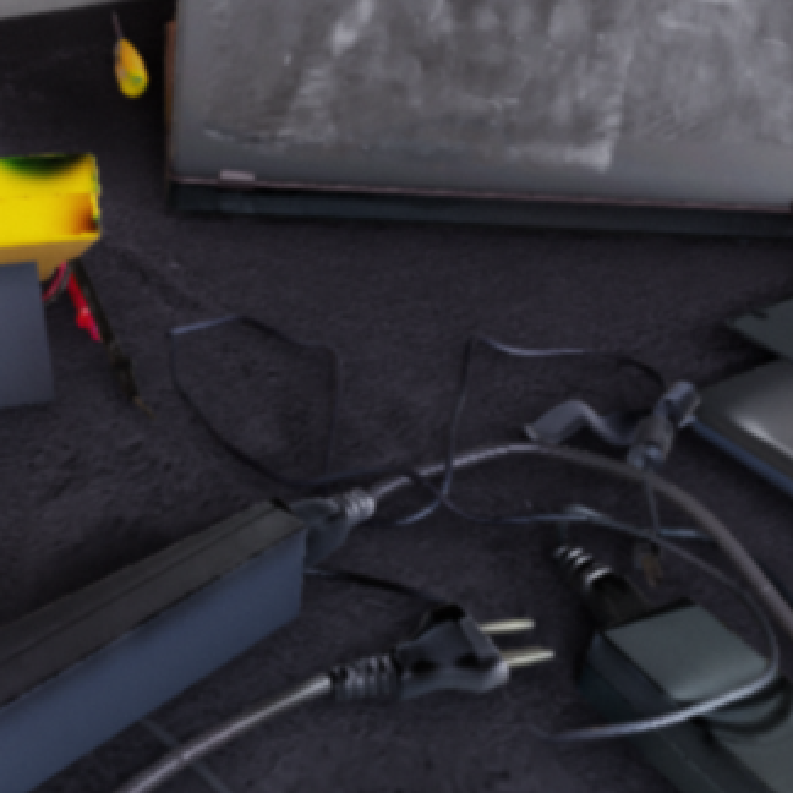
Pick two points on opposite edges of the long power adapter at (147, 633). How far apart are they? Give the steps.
Physical size ≈ 4.3 cm
Edges: (110, 575), (183, 689)
Size in pixels = √((183 - 110)² + (689 - 575)²) = 135 px
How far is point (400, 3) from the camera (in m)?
0.679
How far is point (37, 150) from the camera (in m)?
0.781
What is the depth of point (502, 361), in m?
0.646
